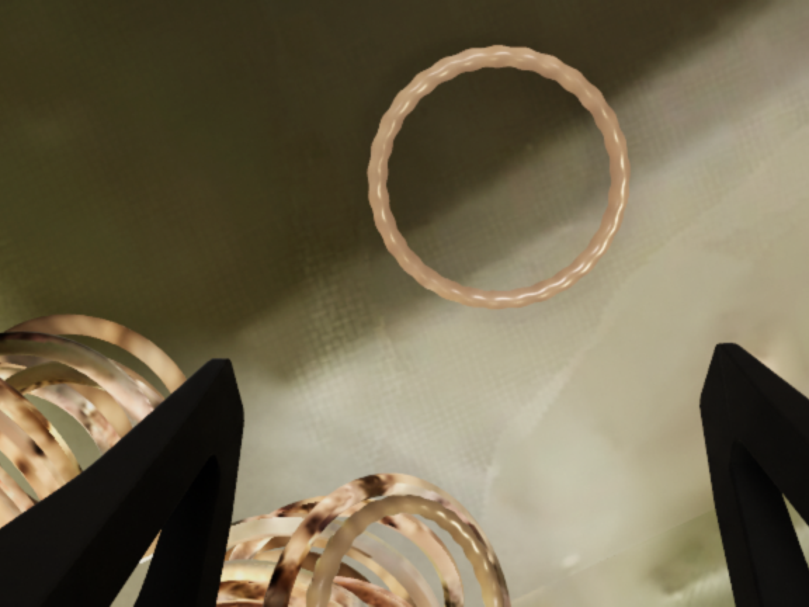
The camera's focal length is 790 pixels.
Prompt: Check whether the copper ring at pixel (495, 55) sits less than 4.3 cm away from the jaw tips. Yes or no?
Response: no

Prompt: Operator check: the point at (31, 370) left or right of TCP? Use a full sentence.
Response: For alignment with the point at (31, 370), the direction of travel is left.

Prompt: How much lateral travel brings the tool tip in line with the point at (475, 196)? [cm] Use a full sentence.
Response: Measured left/right from the fingertips, the point at (475, 196) sits 0.2 cm right.

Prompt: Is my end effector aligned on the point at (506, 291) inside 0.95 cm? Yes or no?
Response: no

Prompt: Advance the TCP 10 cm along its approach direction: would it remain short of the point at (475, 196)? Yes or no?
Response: no

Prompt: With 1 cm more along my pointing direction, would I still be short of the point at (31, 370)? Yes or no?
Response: yes

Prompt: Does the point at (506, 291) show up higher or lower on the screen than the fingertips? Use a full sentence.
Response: In the 2D image, the point at (506, 291) appears higher than the fingertips.

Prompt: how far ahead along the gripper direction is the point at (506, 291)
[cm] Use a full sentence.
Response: The forward distance from the fingertips along the approach axis to the point at (506, 291) is 4.7 cm.

